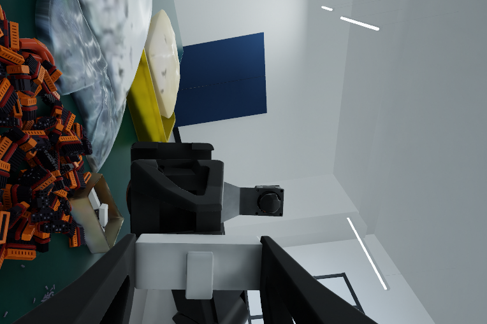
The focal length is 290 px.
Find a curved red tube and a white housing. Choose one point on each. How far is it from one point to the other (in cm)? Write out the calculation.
Curved red tube: at (40, 57), depth ~ 46.0 cm
White housing: at (224, 256), depth ~ 10.6 cm
Offset across the image ~ 36.1 cm
Depth offset = 46.0 - 10.6 = 35.4 cm
Straight-line distance = sqrt(offset across the image**2 + depth offset**2) = sqrt(36.1**2 + 35.4**2) = 50.6 cm
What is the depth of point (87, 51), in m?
0.593
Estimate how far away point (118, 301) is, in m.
0.095
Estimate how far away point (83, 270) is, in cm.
54.2
